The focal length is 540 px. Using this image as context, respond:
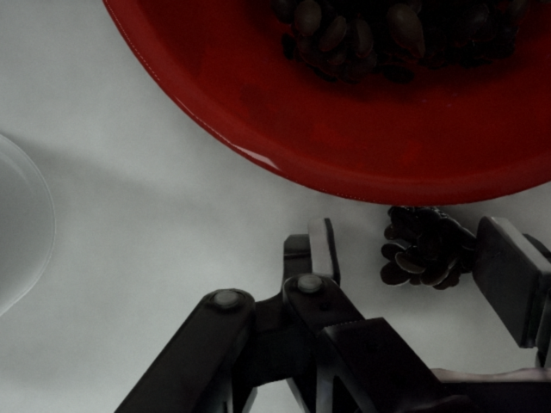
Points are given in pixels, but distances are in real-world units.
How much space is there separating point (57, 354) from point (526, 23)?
193 mm

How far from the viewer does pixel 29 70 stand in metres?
0.18

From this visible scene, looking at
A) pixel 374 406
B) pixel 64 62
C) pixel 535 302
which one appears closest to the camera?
pixel 374 406

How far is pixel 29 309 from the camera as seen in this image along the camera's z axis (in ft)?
0.64

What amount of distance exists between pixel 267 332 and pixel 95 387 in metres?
0.11

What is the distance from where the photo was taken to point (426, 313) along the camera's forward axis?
191 mm

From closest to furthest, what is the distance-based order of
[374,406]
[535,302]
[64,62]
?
[374,406], [535,302], [64,62]

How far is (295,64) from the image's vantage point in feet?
0.56

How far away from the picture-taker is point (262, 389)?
0.20m

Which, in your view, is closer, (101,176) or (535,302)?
(535,302)

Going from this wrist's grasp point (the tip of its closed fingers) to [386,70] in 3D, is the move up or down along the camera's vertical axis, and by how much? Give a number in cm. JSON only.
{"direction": "up", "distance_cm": 5.4}

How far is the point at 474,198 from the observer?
0.13m

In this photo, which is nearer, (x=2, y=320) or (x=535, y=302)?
(x=535, y=302)

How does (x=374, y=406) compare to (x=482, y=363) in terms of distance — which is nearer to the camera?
(x=374, y=406)

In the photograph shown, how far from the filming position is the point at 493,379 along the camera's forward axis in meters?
0.09

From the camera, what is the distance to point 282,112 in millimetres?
150

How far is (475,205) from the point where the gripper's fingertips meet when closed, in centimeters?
3.7

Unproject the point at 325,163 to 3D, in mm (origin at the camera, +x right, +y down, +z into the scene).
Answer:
(12, -10, 129)

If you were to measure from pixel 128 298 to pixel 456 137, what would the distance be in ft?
0.40

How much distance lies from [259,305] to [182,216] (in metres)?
0.07

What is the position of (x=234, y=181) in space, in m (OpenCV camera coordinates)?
(-0.014, -0.009, 0.186)

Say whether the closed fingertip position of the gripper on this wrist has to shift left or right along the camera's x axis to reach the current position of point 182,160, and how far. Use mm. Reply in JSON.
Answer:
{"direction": "left", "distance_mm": 70}

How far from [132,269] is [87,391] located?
48 millimetres

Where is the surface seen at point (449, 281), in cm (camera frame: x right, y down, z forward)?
(5.6, 2.4, 17.3)

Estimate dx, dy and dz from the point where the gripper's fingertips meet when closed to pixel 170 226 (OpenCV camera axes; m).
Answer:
(-0.075, -0.004, 0.021)

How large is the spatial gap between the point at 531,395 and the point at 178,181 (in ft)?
0.42

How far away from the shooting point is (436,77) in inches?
6.76
